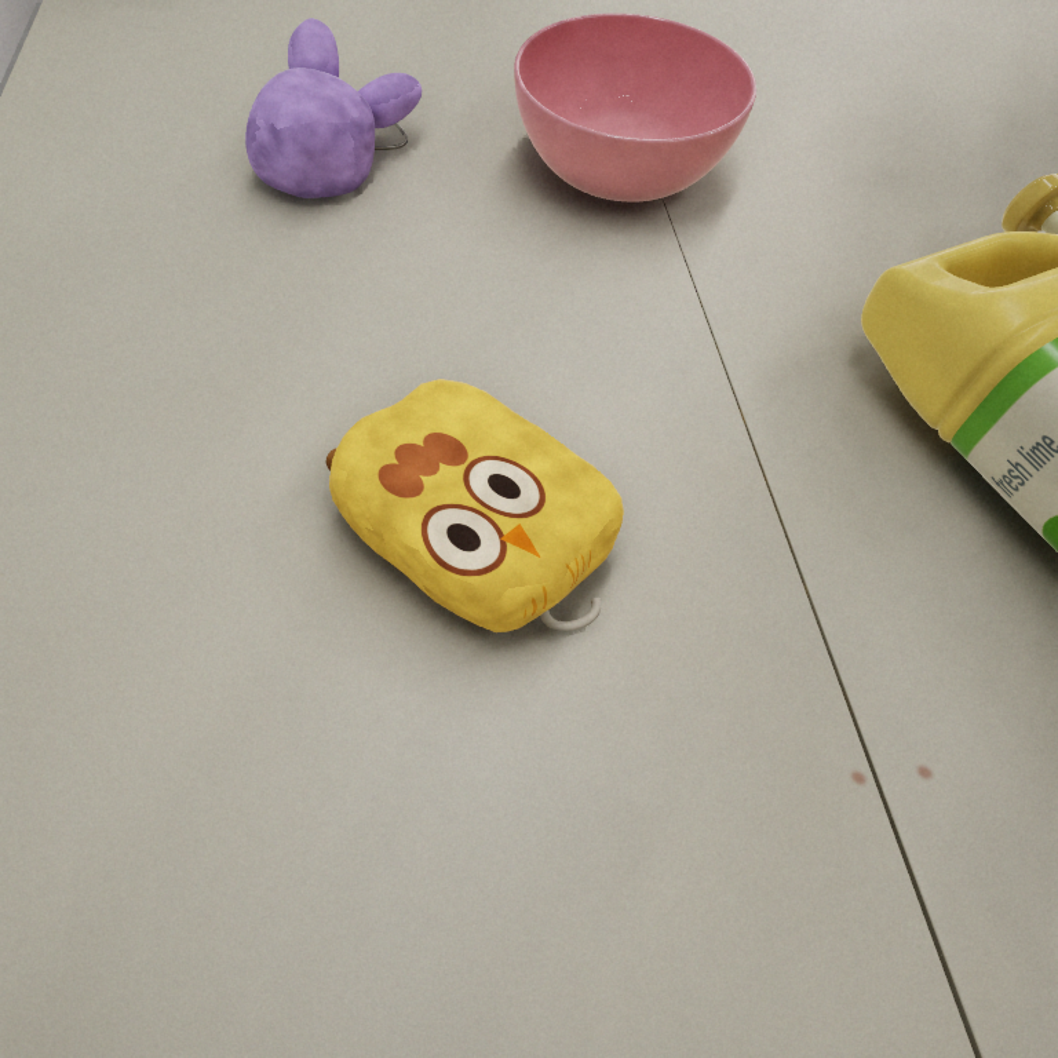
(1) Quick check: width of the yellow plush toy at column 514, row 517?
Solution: ~10.4 cm
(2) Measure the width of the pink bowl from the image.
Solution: ~13.1 cm
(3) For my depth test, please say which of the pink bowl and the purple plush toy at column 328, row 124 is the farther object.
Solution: the pink bowl
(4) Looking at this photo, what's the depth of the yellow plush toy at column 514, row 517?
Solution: ~25.6 cm
